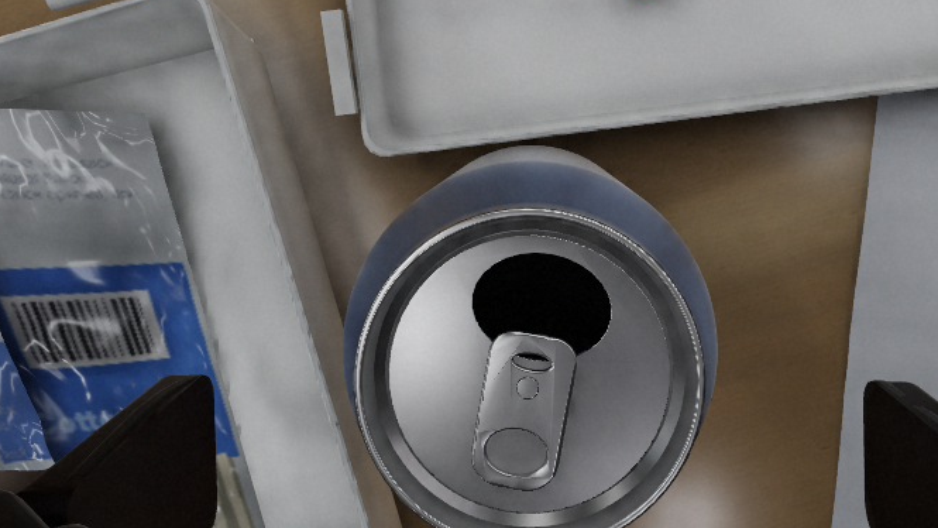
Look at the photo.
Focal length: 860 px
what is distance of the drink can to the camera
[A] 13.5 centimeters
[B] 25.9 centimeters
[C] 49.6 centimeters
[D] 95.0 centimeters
A
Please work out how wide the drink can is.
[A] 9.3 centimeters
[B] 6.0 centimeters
B
